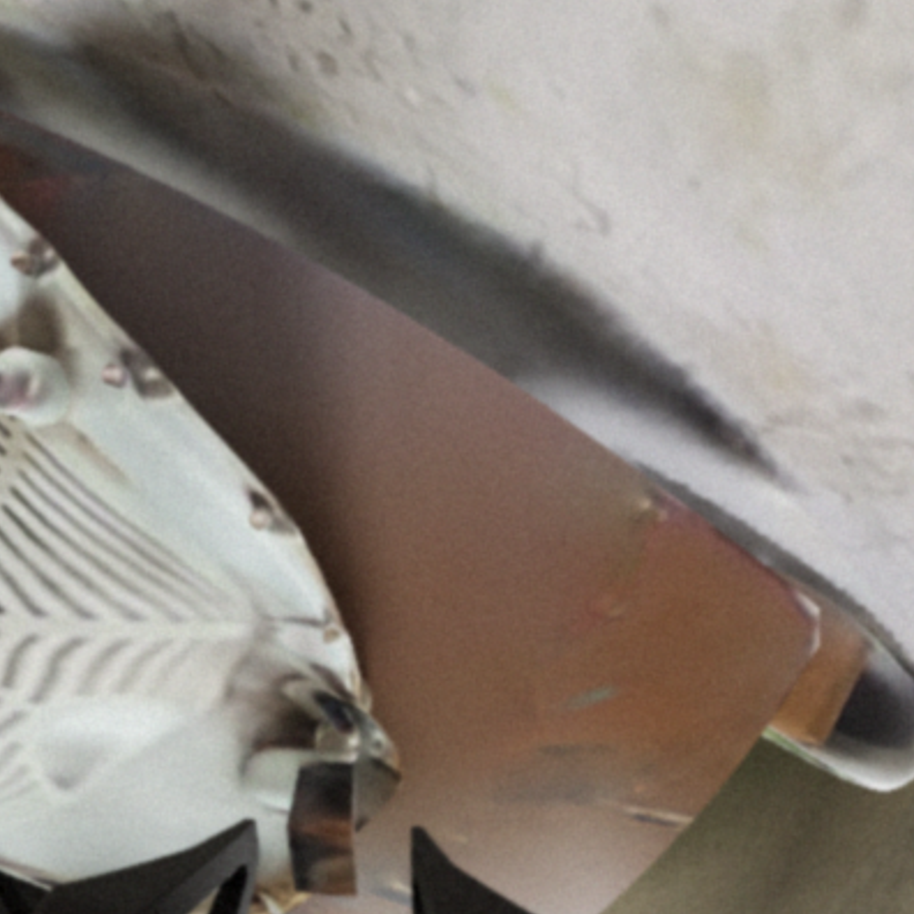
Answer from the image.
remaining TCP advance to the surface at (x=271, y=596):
0.018 m.
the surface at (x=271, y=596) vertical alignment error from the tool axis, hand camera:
Up 0.071 m.
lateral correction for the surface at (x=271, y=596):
Left.
